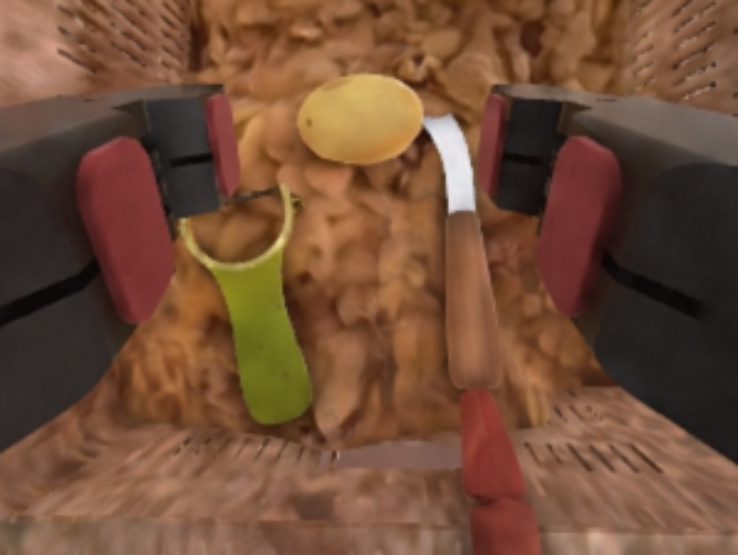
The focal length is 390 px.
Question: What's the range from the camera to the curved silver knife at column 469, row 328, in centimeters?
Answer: 19.5 cm

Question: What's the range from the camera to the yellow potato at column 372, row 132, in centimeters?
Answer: 19.9 cm

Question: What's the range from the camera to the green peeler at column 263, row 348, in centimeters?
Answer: 19.1 cm

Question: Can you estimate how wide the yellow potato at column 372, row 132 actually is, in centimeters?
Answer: 4.5 cm

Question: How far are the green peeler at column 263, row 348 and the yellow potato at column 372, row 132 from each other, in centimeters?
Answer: 12.2 cm

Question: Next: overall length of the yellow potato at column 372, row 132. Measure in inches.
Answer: 2.6 in

